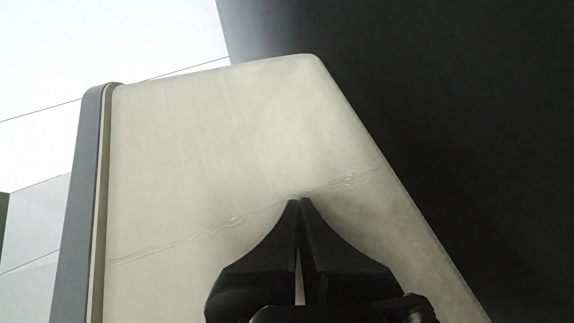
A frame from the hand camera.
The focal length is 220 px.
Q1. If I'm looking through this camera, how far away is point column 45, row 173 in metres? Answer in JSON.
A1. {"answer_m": 1.077}

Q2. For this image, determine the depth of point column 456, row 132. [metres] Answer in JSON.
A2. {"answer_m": 0.147}

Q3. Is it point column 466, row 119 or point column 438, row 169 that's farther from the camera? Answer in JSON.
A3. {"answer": "point column 438, row 169"}

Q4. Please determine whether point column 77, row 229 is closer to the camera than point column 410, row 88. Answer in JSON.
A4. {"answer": true}

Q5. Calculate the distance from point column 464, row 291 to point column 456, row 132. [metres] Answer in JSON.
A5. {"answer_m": 0.099}

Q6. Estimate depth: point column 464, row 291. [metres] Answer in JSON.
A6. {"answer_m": 0.111}

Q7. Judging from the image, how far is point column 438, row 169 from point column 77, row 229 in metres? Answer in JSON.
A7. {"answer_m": 0.246}

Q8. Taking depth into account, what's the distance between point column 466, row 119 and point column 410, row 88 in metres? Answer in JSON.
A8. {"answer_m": 0.047}

